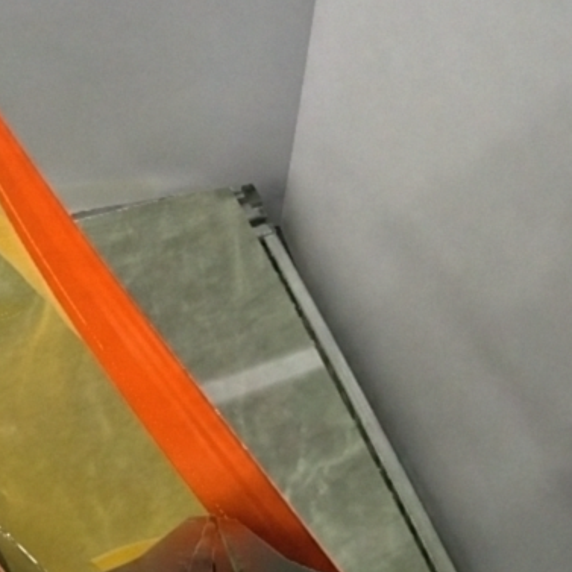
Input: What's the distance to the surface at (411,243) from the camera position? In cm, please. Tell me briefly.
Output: I'd say 31.5 centimeters.
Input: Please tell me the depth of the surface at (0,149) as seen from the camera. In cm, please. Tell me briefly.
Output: Roughly 15.3 centimeters.
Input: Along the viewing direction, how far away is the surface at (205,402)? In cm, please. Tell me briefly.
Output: Roughly 10.9 centimeters.
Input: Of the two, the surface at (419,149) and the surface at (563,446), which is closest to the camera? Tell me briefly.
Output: The surface at (563,446).
